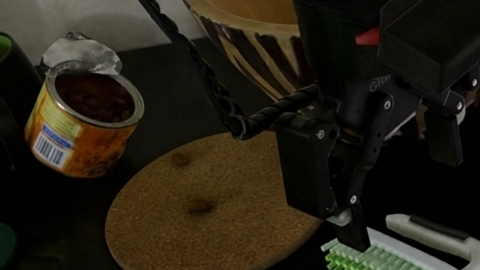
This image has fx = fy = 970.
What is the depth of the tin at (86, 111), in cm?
78.8
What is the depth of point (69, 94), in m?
0.828
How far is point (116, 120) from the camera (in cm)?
82.4
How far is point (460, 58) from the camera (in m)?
0.428
